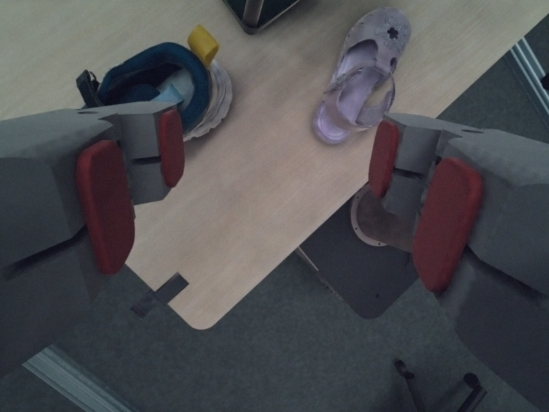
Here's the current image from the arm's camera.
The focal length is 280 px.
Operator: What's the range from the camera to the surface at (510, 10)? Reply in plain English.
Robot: Around 41.7cm.
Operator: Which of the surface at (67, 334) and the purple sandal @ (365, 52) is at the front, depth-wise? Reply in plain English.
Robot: The closer one is the purple sandal @ (365, 52).
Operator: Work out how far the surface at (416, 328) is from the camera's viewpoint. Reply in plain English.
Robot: It's about 119.1cm away.
